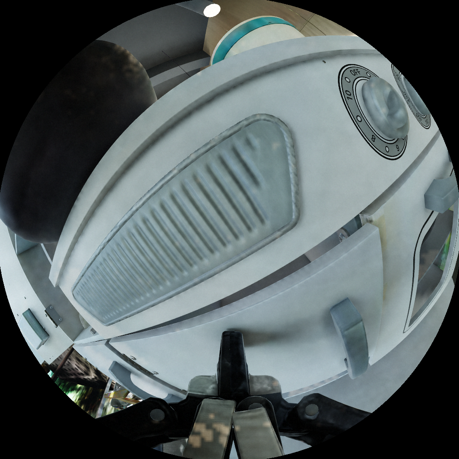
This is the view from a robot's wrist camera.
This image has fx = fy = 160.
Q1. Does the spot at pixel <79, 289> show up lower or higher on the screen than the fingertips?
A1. Higher

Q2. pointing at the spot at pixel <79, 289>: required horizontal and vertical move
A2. Left by 123mm, then up by 11mm

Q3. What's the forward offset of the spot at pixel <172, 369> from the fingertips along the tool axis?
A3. ~17mm

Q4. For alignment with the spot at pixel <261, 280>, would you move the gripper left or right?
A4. Right

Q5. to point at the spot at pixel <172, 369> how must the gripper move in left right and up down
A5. Left by 55mm, then down by 73mm

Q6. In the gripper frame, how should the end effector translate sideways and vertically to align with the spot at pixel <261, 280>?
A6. Right by 74mm, then down by 105mm

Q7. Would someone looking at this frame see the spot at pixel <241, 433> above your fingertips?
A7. No

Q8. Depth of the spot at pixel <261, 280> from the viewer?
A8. ~361mm

